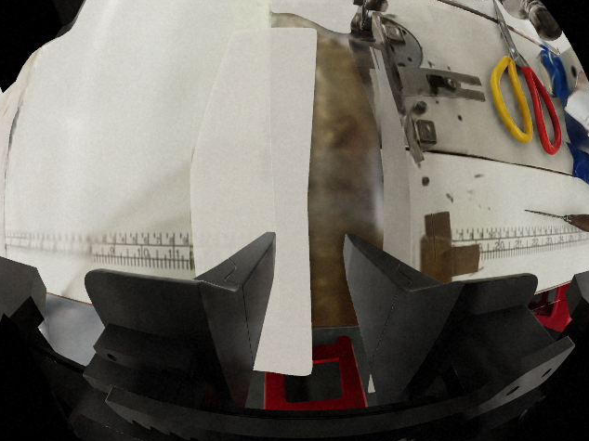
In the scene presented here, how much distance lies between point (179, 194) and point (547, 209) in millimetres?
301

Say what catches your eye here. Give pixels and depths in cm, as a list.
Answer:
- awl (578, 218): 13.2 cm
- scissors (512, 127): 14.1 cm
- blue cloth (575, 171): 14.5 cm

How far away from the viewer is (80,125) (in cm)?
15.2

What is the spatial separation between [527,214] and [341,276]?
16.9 cm

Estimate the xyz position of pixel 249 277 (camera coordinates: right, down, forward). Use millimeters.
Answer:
(-12, 15, 67)

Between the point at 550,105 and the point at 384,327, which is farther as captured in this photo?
the point at 550,105

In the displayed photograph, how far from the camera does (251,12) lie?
153 millimetres

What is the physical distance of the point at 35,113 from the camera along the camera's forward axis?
154 mm

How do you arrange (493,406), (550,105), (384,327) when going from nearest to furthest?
(493,406)
(384,327)
(550,105)

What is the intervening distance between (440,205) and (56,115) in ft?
1.123

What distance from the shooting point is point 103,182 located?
0.149 meters

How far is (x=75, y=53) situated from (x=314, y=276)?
0.329 m

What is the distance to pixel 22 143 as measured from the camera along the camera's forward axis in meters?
0.152

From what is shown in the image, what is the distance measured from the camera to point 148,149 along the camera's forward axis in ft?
0.491

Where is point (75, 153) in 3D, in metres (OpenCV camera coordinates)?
(-0.184, -0.056, 0.151)

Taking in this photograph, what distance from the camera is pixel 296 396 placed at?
2.923 ft

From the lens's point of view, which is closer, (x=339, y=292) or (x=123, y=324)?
(x=123, y=324)

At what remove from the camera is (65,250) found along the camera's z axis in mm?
147
